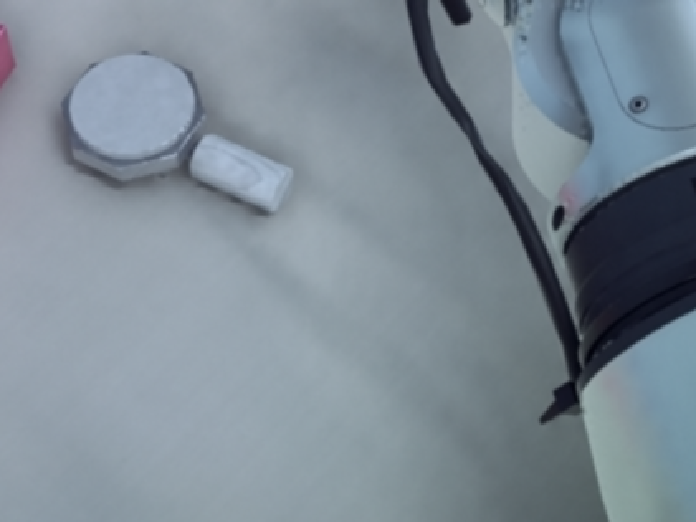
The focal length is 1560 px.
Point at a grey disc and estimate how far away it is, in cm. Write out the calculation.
Pixel: (147, 103)
Endpoints: (72, 89), (291, 184)
Size in pixels = sqrt((291 - 72)^2 + (184 - 89)^2) = 239 px
True size ≈ 7.8 cm
Distance from the camera = focal length * true size / size in pixels = 1560 * 7.8 / 239 = 50.9 cm
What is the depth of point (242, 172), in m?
0.489
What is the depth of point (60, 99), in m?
0.524
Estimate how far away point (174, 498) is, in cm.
45.3
